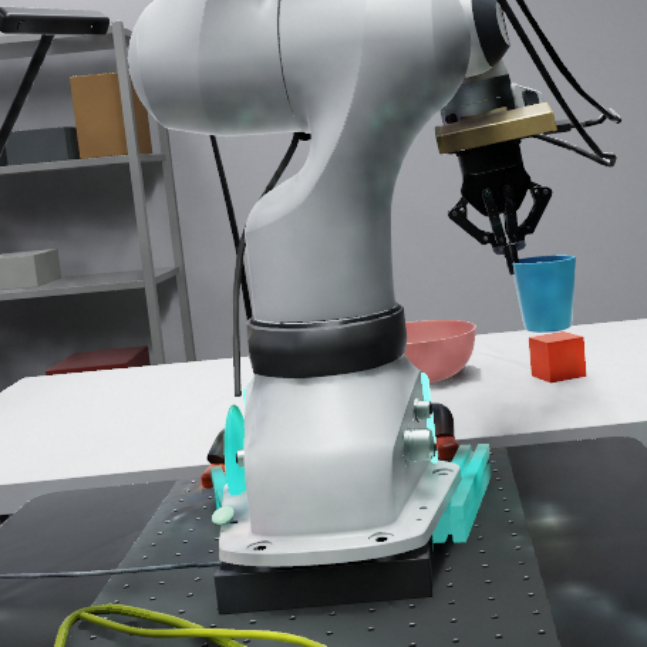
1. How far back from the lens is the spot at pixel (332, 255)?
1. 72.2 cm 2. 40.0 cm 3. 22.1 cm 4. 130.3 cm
1
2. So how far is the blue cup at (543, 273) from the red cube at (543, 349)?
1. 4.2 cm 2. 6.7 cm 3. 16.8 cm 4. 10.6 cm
3
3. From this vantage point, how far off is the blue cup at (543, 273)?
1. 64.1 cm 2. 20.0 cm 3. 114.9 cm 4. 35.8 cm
3
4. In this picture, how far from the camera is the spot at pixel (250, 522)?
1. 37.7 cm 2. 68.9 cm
2
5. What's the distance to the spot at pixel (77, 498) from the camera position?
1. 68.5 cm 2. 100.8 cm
2
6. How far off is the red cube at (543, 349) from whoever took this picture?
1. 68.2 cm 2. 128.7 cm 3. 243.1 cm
2
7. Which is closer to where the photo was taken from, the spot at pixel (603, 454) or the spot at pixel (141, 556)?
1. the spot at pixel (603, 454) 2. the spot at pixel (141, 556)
2
